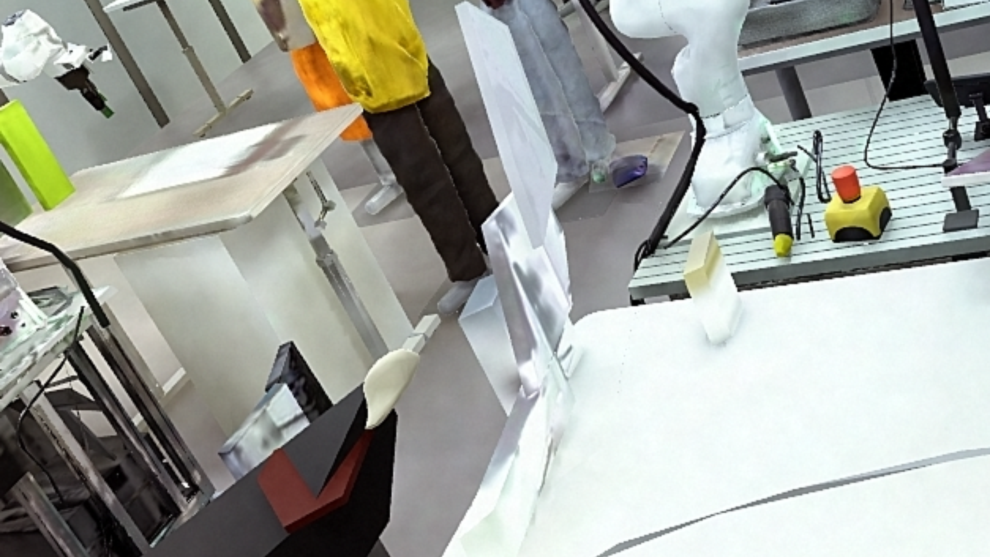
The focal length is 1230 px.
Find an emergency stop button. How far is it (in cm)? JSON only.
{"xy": [858, 210], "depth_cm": 183.5}
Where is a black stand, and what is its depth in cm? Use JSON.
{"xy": [982, 97], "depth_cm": 195.5}
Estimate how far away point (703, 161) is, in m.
2.071
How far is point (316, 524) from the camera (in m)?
1.913
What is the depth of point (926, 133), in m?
2.085
